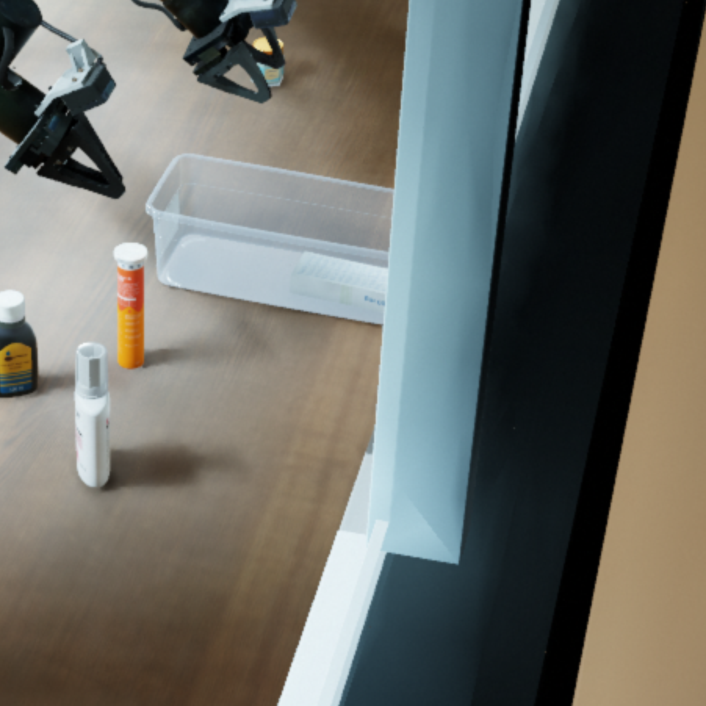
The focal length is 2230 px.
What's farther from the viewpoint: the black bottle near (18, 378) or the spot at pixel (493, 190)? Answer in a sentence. Comparing the black bottle near (18, 378) with the spot at pixel (493, 190), the object at greater depth is the black bottle near (18, 378).
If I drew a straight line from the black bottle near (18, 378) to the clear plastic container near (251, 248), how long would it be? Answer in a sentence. Taking depth into account, the black bottle near (18, 378) and the clear plastic container near (251, 248) are 0.30 metres apart.
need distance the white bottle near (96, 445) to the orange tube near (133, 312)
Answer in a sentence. A string stretched from the white bottle near (96, 445) to the orange tube near (133, 312) would measure 0.20 metres.
